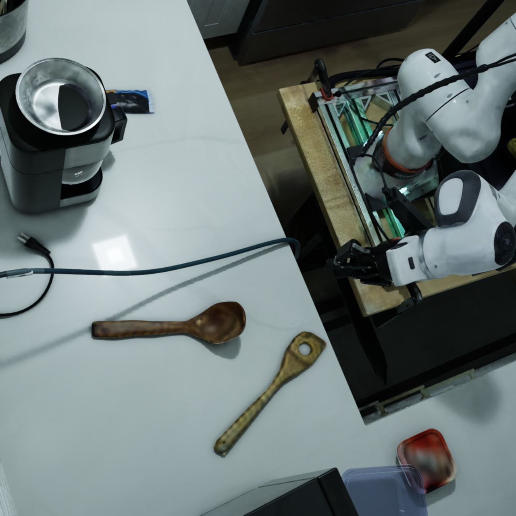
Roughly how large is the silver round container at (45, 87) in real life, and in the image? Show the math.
True size ≈ 13.5 cm
Edges: (16, 85), (105, 107)
Apparent size = sqrt((105 - 16)^2 + (107 - 85)^2) = 92 px
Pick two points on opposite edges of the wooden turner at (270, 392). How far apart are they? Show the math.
True size ≈ 29.3 cm
Edges: (223, 455), (315, 334)
Apparent size = sqrt((315 - 223)^2 + (455 - 334)^2) = 152 px
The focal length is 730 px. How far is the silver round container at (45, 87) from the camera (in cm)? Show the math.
Distance from the camera = focal length * true size / apparent size = 730 * 13.5 / 92 = 107.1 cm
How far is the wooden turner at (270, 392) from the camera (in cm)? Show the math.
Distance from the camera = focal length * true size / apparent size = 730 * 29.3 / 152 = 140.7 cm
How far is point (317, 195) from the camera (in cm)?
178.1
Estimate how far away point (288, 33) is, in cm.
259.4
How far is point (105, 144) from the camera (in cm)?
118.2
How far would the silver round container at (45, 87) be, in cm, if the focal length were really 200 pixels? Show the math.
Distance from the camera = focal length * true size / apparent size = 200 * 13.5 / 92 = 29.3 cm
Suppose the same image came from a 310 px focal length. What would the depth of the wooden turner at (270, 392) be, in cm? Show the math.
Distance from the camera = focal length * true size / apparent size = 310 * 29.3 / 152 = 59.8 cm
